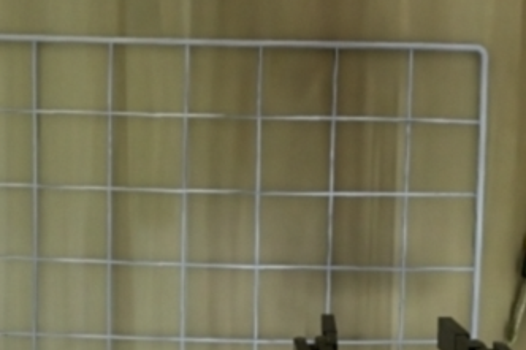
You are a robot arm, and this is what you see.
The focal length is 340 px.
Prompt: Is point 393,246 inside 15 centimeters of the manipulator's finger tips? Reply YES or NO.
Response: YES.

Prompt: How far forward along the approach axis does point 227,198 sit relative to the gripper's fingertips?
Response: 4.5 centimeters.

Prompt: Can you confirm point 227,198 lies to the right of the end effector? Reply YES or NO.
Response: NO.

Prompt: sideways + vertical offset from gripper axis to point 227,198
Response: Left 9.7 centimeters and up 7.1 centimeters.

